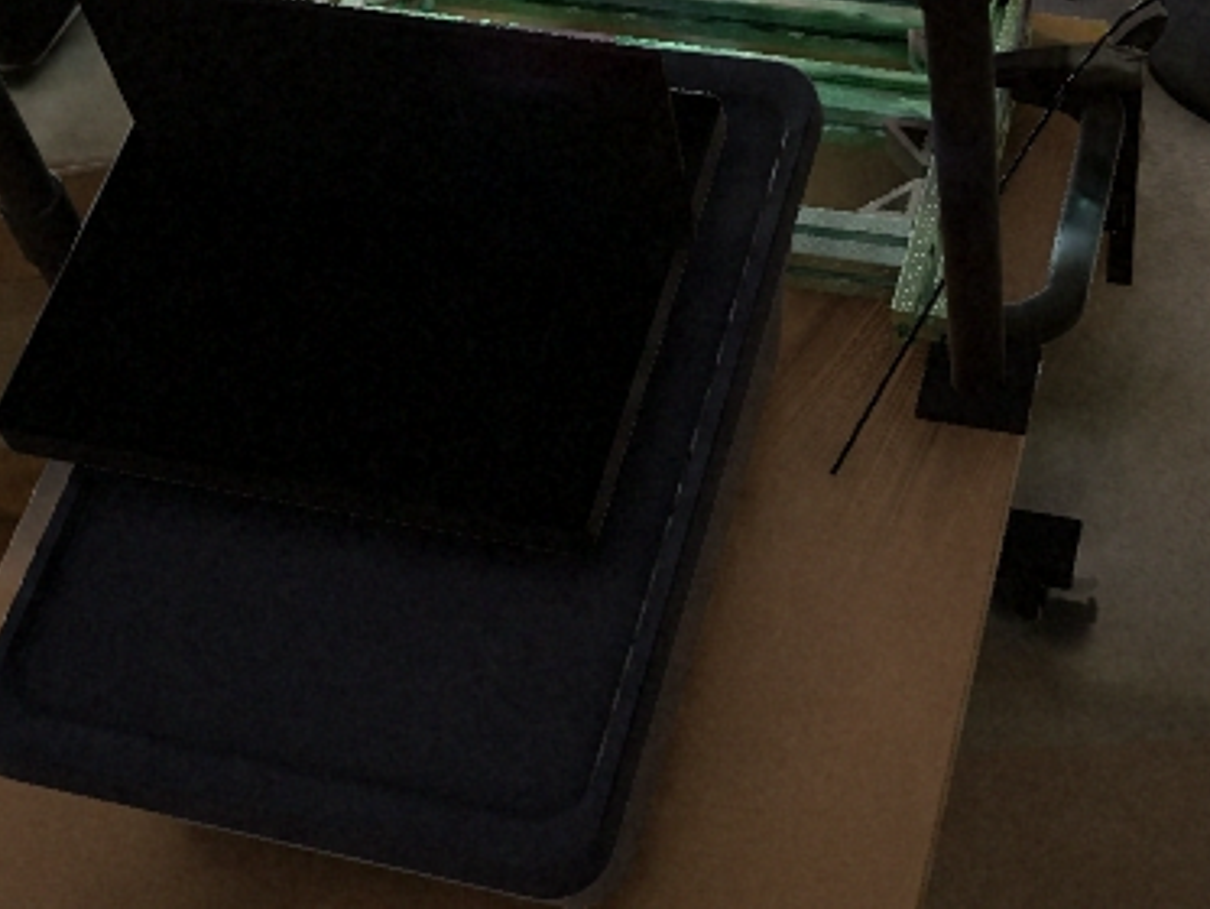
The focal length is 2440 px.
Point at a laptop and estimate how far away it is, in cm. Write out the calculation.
Pixel: (394, 170)
Edges: (316, 509), (406, 13)
Size in pixels = √((406 − 316)² + (509 − 13)²) = 504 px
True size ≈ 27.0 cm
Depth = focal length × true size / size in pixels = 2440 × 27.0 / 504 = 130.7 cm
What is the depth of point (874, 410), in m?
1.55
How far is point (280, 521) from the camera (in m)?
1.34
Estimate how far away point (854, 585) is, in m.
1.49
